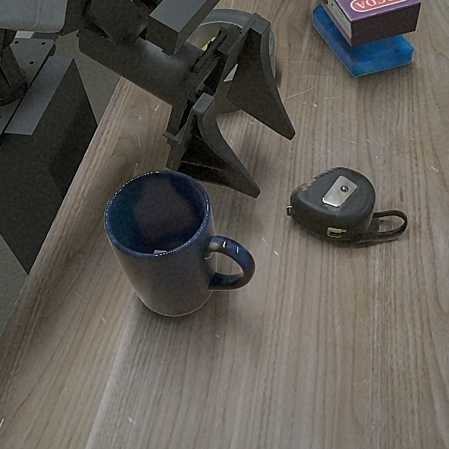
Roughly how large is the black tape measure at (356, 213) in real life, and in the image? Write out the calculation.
Actual size ≈ 9.8 cm
Edges: (300, 185), (400, 235)
Apparent size = √((400 − 300)² + (235 − 185)²) = 112 px
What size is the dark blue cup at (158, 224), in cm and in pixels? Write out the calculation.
Actual size ≈ 12.1 cm
Edges: (127, 181), (209, 296)
Apparent size = √((209 − 127)² + (296 − 181)²) = 141 px
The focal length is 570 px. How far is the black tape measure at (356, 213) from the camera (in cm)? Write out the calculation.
Distance from the camera = focal length × actual size / apparent size = 570 × 9.8 / 112 = 49.9 cm
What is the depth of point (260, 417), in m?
0.429
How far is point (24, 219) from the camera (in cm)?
82.0
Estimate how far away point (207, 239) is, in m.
0.428
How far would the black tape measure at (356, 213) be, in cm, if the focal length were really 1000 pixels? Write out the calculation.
Distance from the camera = focal length × actual size / apparent size = 1000 × 9.8 / 112 = 87.5 cm
